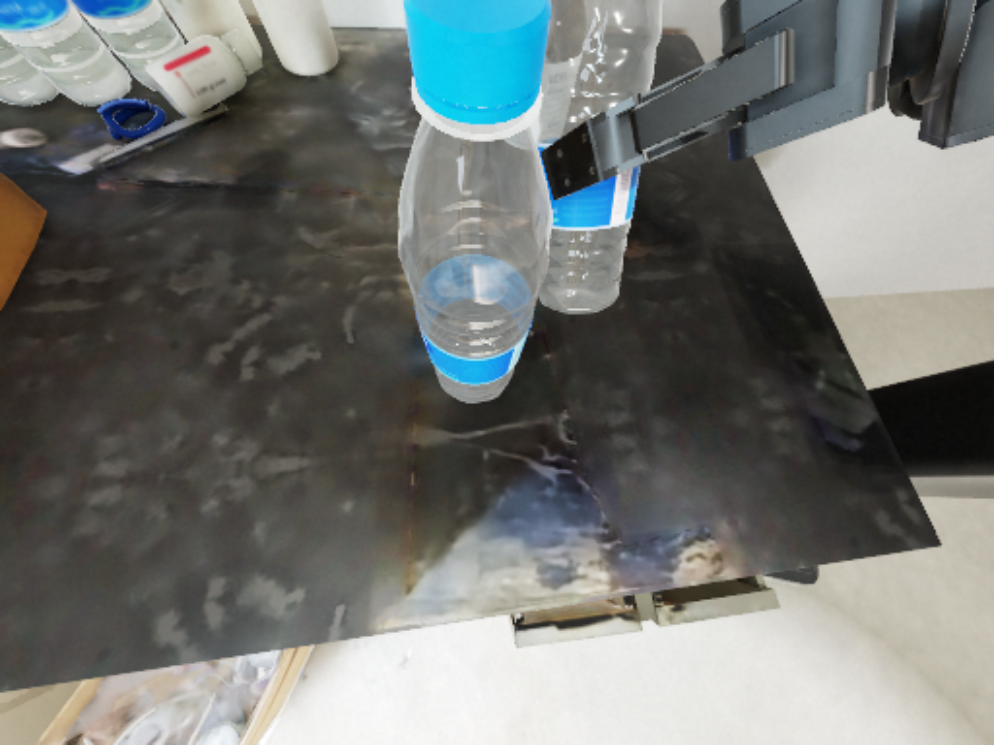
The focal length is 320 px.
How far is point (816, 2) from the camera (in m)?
0.107
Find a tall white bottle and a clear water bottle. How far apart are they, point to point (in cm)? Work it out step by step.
Tall white bottle: pixel (298, 49), depth ≈ 35.1 cm
Clear water bottle: pixel (494, 208), depth ≈ 9.0 cm
Gap in the image plane ≈ 37.4 cm
Depth gap = 35.1 − 9.0 = 26.1 cm
Total distance = √(gap in the image plane² + depth gap²) = √(37.4² + 26.1²) = 45.6 cm
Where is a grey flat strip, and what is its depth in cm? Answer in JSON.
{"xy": [121, 154], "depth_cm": 31.5}
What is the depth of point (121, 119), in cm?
32.8
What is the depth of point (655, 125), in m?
0.137
